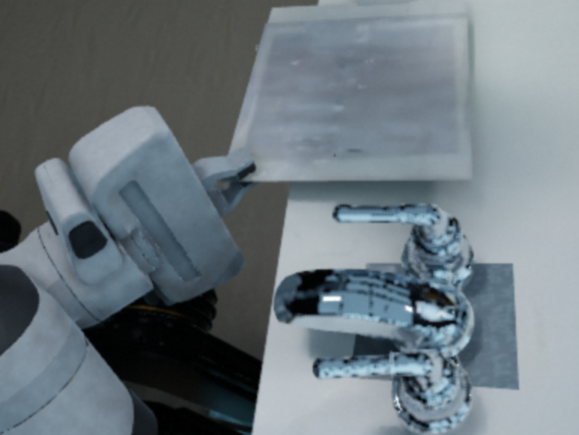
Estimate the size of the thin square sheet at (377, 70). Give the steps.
True size: about 19.7 cm
Opposite edges: (252, 72), (469, 70)
Size in pixels = sqrt((469 - 252)^2 + (72 - 70)^2) = 217 px
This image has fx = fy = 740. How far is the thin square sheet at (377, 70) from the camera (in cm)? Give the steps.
Depth = focal length * true size / size in pixels = 740 * 19.7 / 217 = 67.2 cm
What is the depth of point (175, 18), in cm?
176.1
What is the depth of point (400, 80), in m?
0.640
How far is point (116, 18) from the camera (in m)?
1.792
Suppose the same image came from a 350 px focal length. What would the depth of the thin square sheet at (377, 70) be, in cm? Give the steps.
Depth = focal length * true size / size in pixels = 350 * 19.7 / 217 = 31.8 cm
